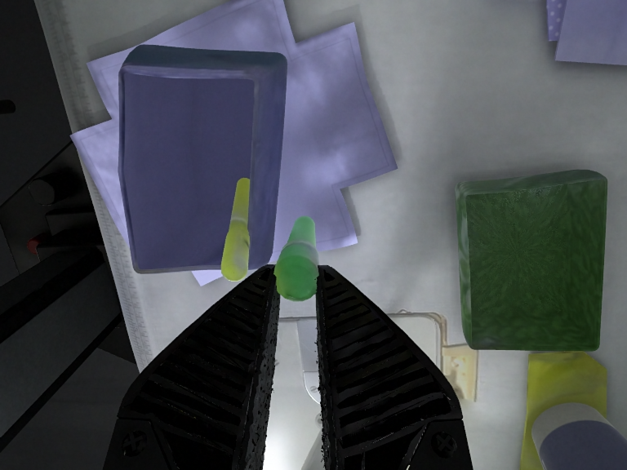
How far in front of the tool tip does the dark green box at pixel (540,252) sit along the gripper's axis, ignoring sideways offset? Reply in plain English.
Still 146 mm.

What is the forward (approach-axis) distance from the jaw tips to the yellow marker at pixel (237,251)? Reply in plain English.
The yellow marker at pixel (237,251) is 61 mm ahead.

Left/right offset of the dark green box at pixel (540,252) with respect to the end effector? Reply in plain English.
Estimate: 181 mm right.

Which way is the yellow marker at pixel (237,251) from the fingertips, left or right, and how far? Reply in plain English.
About 32 mm left.

